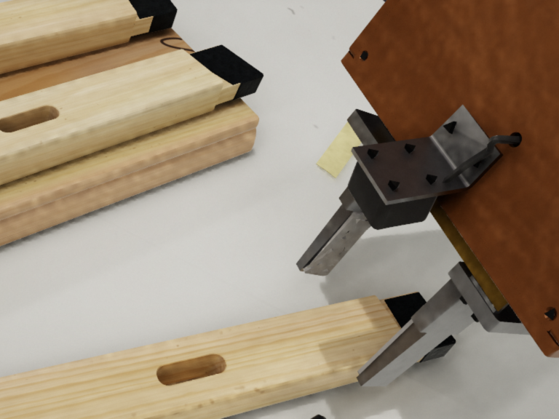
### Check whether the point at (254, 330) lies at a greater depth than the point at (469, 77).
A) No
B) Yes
B

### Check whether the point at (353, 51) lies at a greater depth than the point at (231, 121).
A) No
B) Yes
A

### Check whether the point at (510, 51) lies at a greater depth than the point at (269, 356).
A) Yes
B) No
B

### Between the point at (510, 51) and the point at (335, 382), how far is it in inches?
7 inches

